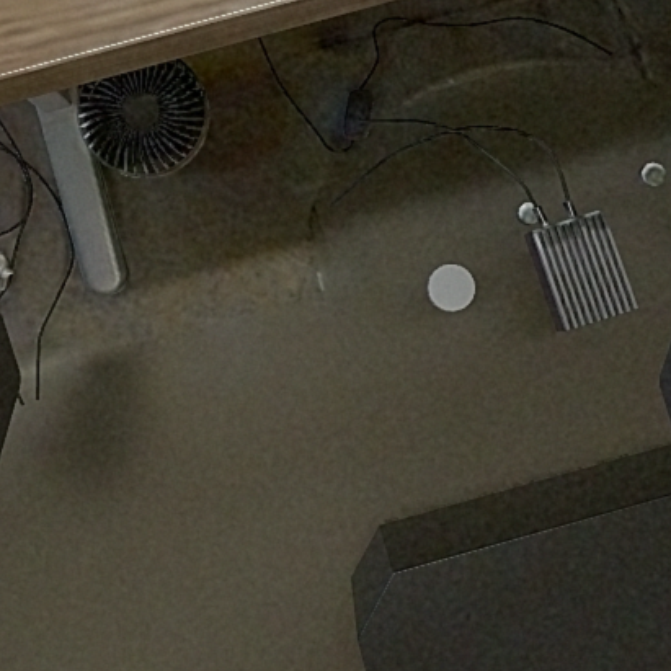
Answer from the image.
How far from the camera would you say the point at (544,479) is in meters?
1.137 metres
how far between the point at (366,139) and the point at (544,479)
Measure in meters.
0.623 metres
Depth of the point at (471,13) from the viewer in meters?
1.132 metres
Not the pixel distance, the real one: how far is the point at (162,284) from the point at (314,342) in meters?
0.268 metres
